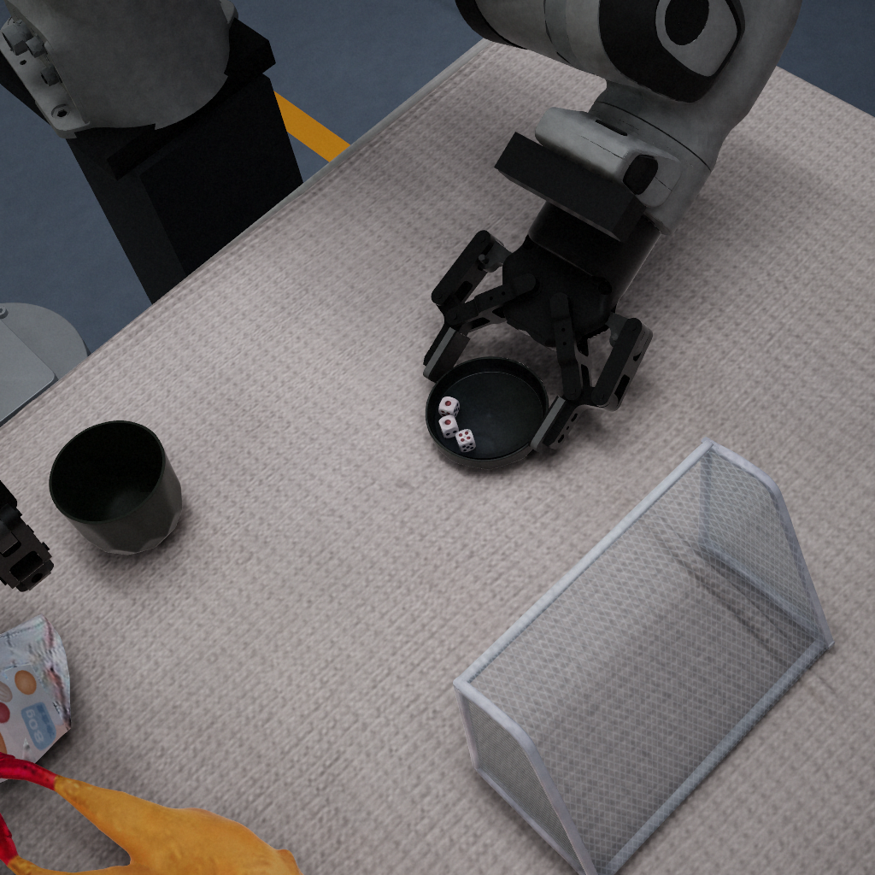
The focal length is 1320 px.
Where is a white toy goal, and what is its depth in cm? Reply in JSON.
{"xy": [557, 720], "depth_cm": 65.3}
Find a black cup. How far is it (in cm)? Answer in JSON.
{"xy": [109, 468], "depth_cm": 87.8}
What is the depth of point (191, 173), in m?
1.100
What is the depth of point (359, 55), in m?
2.160
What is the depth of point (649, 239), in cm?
83.4
